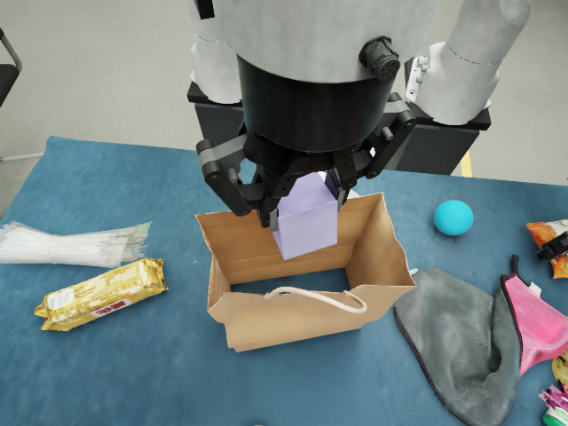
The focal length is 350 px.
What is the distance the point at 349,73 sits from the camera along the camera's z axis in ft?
0.393

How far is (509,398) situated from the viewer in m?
0.472

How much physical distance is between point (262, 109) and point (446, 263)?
1.829 feet

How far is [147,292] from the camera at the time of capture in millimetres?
558

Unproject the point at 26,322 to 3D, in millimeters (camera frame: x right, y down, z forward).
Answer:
(-412, 175, 555)

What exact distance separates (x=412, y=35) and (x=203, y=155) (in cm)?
12.2

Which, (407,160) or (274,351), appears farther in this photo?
(407,160)

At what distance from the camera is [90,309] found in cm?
52.3

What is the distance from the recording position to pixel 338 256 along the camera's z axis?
56.1 centimetres

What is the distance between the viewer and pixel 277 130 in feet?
0.526

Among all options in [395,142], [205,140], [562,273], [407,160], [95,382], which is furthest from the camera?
[407,160]

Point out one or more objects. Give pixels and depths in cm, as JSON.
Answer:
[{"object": "blue ball", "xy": [449, 215], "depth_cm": 59.5}, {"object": "gold package", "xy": [104, 293], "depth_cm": 53.1}, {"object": "brown paper bag", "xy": [383, 272], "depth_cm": 42.1}, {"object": "straws", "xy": [82, 252], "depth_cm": 55.7}]

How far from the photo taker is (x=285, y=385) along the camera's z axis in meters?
0.512

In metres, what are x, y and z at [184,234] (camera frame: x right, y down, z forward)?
(-0.182, 0.040, 0.633)

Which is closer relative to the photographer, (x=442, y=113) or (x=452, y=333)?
(x=452, y=333)

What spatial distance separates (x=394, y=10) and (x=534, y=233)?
64.8 cm

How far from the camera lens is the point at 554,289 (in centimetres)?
58.7

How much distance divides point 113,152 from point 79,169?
73 millimetres
